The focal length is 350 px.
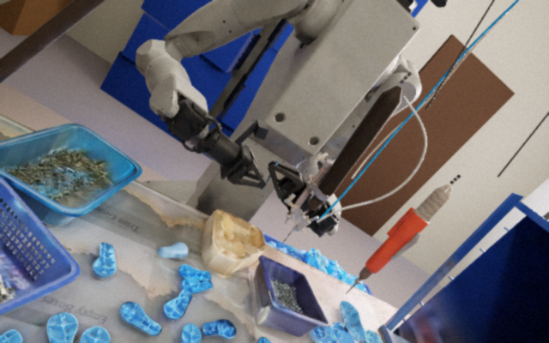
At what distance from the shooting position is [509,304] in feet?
3.187

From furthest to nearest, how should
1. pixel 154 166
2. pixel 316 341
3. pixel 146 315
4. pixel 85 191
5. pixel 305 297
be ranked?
pixel 154 166 → pixel 305 297 → pixel 316 341 → pixel 85 191 → pixel 146 315

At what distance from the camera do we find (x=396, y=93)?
0.579 meters

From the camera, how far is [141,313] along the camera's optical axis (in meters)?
0.550

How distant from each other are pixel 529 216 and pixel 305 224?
55.7 centimetres

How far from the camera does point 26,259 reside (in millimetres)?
492

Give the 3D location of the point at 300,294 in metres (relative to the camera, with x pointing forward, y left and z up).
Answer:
(0.827, -0.063, -0.295)

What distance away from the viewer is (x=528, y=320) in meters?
1.007

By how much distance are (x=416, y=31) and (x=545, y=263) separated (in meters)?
0.697

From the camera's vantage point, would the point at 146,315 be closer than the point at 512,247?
Yes

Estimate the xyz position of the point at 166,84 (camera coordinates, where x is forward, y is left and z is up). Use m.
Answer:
(0.734, 0.229, 0.185)

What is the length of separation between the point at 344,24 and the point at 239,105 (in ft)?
6.293

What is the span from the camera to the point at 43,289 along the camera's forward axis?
43.0 centimetres

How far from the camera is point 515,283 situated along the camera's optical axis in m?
0.936

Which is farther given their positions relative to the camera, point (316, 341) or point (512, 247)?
point (512, 247)

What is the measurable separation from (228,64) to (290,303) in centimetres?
207.6

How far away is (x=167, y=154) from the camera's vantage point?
2.502 meters
